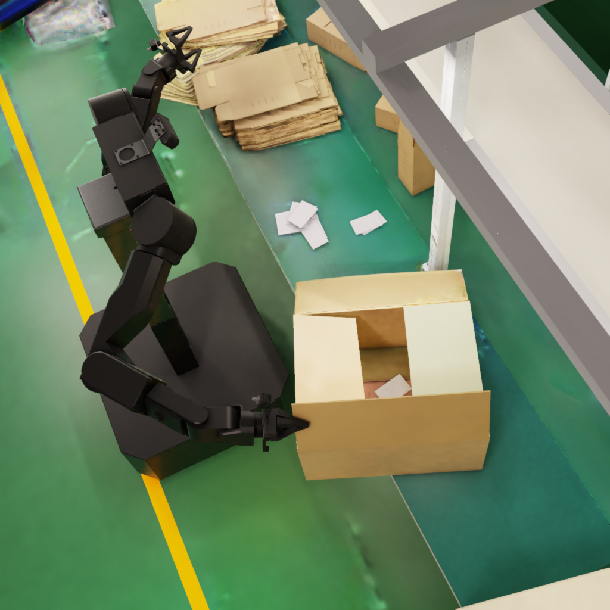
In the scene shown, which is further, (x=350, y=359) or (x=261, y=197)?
(x=261, y=197)

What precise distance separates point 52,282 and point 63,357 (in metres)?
0.36

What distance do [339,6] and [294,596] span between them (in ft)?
6.05

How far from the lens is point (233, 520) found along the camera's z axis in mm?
2819

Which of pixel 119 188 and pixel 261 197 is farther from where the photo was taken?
pixel 261 197

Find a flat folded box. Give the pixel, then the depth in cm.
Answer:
(273,25), 282.6 cm

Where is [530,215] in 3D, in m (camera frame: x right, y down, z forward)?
(0.495, -0.195, 1.830)

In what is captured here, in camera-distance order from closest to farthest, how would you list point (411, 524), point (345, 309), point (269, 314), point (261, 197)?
point (345, 309), point (261, 197), point (411, 524), point (269, 314)

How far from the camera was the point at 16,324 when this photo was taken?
3.29 m

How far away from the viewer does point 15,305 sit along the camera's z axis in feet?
10.96

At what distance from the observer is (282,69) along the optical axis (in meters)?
2.72

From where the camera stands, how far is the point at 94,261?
340.6 centimetres

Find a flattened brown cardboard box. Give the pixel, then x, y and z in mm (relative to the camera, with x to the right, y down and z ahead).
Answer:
(246, 88), at (-188, -700, 2695)

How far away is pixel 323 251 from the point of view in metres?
2.46

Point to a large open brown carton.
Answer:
[386,329]

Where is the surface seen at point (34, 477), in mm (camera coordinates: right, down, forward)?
(-963, 614, 2967)

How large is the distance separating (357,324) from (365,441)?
1.208 ft

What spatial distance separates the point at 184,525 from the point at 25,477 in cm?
62.2

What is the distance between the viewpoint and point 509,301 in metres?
2.31

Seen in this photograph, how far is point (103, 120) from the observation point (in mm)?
2111
